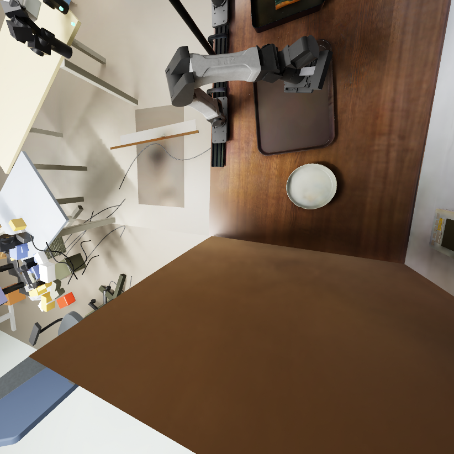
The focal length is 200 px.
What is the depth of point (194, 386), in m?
0.273
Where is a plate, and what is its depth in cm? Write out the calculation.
Pixel: (314, 184)
Edges: (304, 165), (318, 208)
Size in pixels = √((318 - 304)² + (208 - 165)²) = 45 px
Actual size ≈ 18.6 cm
Distance = focal length × actual size / size in pixels = 200 × 18.6 / 45 = 82.7 cm
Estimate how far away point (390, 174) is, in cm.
74.7
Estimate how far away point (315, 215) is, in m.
0.856
